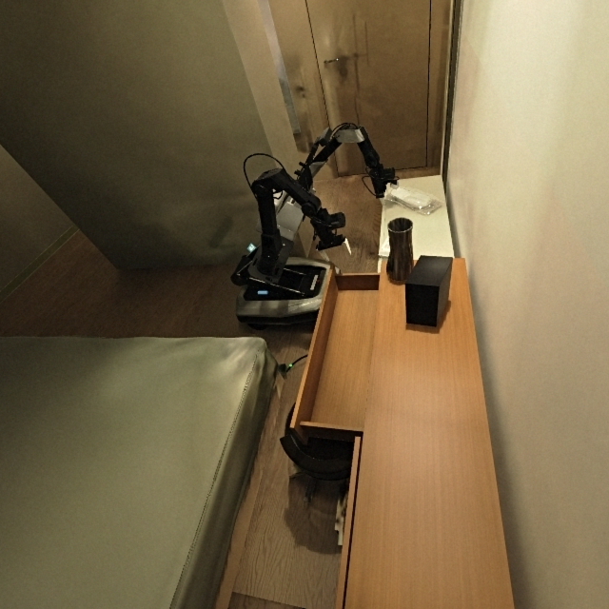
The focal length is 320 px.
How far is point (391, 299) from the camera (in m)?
1.156
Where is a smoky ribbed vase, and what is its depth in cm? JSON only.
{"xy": [399, 240], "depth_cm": 105.3}
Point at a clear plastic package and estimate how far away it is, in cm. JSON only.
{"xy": [405, 193], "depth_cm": 182.7}
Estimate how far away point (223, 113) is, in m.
1.793
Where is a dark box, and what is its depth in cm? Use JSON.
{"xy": [426, 272], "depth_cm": 94.7}
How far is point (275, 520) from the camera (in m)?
1.399
